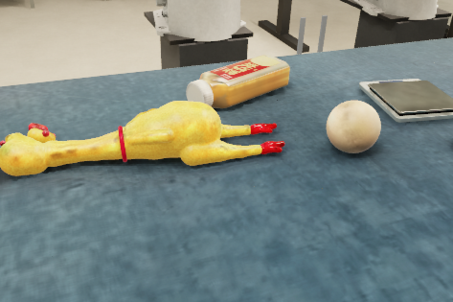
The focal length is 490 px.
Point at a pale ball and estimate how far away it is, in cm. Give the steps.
Pixel: (349, 120)
Opposite edges: (326, 127), (381, 127)
Size in the image = 381 - 326 = 55 px
Actual size ≈ 6.2 cm
Depth = focal length · actual size / size in the image = 490 · 6.2 / 55 = 55.2 cm
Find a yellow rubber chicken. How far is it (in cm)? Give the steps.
Pixel: (184, 132)
Opposite edges: (0, 144), (275, 127)
Size in the image = √((275 - 0)² + (144 - 127)²) = 276 px
Actual size ≈ 32.2 cm
Depth = focal length · actual size / size in the image = 490 · 32.2 / 276 = 57.2 cm
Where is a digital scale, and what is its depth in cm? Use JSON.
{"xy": [407, 104], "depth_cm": 67.1}
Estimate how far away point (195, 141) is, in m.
0.54
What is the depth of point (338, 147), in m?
0.58
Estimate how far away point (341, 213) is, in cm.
48.9
